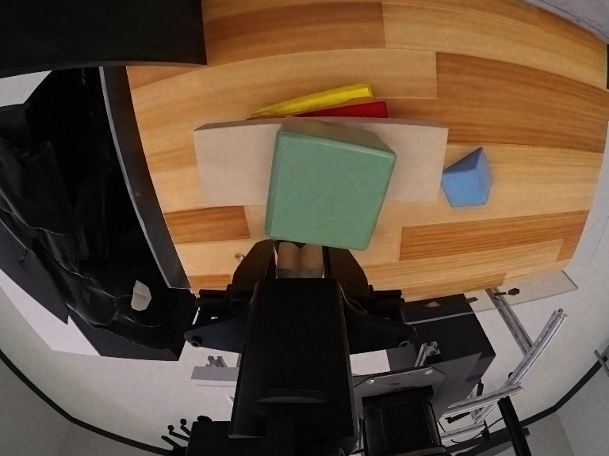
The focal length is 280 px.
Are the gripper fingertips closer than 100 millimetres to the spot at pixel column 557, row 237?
no

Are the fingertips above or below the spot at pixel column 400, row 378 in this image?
above

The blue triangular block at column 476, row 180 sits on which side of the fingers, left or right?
right

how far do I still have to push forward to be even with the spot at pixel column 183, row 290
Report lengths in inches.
7.7 inches

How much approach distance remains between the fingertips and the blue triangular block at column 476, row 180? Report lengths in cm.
1.1 centimetres

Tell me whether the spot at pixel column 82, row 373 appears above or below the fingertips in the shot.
below

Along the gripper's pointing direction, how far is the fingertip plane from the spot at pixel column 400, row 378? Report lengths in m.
0.008 metres

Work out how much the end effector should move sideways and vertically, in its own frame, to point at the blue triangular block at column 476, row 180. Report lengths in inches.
right 4.3 inches; up 1.9 inches

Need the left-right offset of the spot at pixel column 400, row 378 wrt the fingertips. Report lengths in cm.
right 10.7 centimetres

